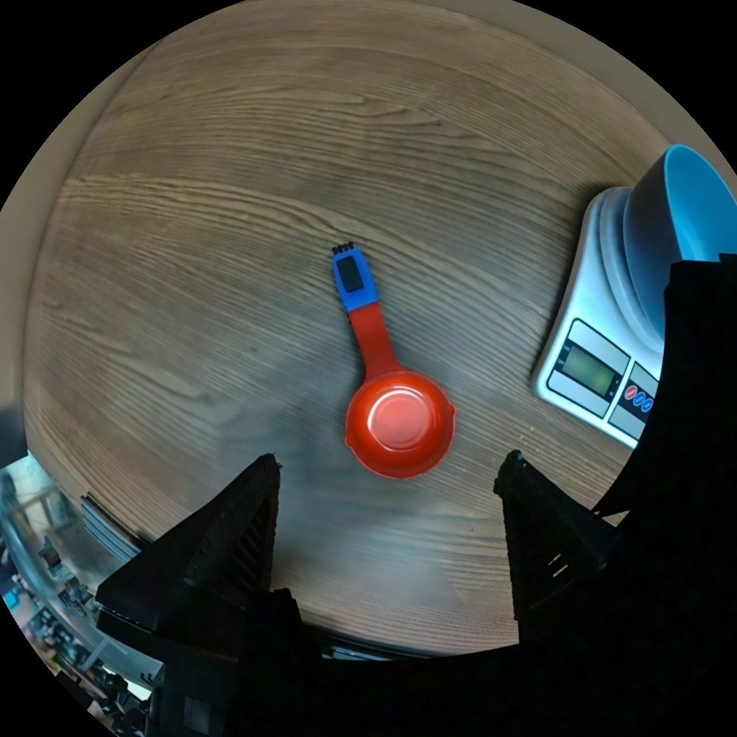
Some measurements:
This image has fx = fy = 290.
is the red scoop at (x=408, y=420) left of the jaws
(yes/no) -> No
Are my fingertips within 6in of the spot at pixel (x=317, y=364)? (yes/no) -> Yes
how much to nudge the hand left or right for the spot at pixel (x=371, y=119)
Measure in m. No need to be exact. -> Left 0.01m
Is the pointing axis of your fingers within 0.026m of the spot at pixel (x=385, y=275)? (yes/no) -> No
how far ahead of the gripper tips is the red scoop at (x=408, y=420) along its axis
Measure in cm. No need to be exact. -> Approximately 8cm
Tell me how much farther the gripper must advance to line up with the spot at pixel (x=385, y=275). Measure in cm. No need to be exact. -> Approximately 13cm
